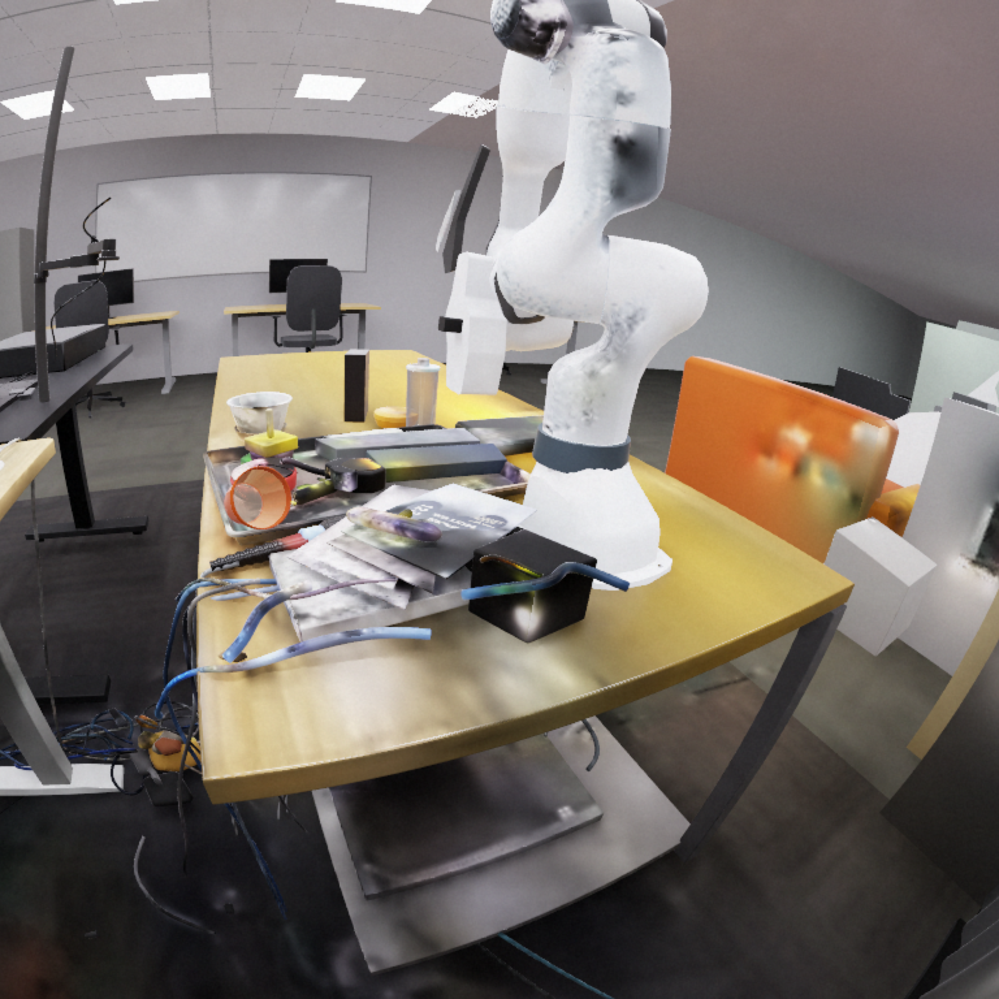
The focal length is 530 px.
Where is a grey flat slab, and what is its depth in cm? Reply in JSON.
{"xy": [325, 445], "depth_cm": 88.4}
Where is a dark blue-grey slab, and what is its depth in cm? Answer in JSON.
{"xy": [478, 458], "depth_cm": 87.0}
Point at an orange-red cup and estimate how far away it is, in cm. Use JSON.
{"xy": [254, 502], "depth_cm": 66.1}
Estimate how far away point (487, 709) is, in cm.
40.0
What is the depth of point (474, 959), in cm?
68.6
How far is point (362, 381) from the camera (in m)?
1.089
